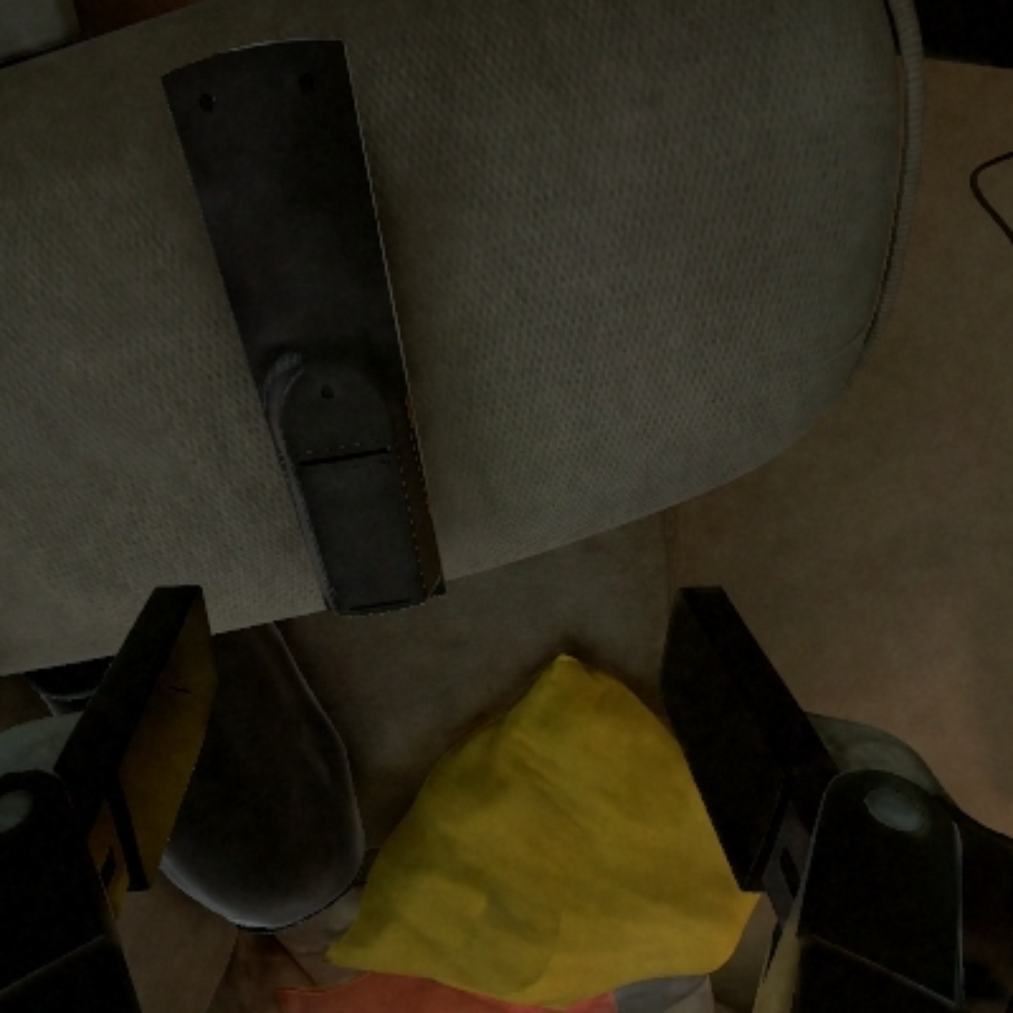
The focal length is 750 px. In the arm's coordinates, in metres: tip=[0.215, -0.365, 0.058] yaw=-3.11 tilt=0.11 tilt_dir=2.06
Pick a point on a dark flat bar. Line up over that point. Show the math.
Dark flat bar: pixel (282, 138)
Where the gripper would land: (404, 308)
Gap right in the picture ≈ -0.032 m
Gap up in the picture ≈ 0.052 m
Picture right, in the arm's axes = (cos(yaw), sin(yaw)) = (cos(-3.11), sin(-3.11)) = (-1.000, -0.032)
Picture up, in the arm's axes = (-sin(yaw), cos(yaw)) = (0.032, -1.000)
Move = gap right × picture right + gap up × picture up = -0.032 × (-1.000, -0.032) + 0.052 × (0.032, -1.000) = (0.034, -0.051) m
Goal = tip + move = (0.215, -0.365) + (0.034, -0.051) = (0.249, -0.416) m
Length of the move = √(0.034² + (-0.051)²) = 0.061 m
Lined up to begin with (within 0.02 m)? 0.061 ≥ 0.02, so no
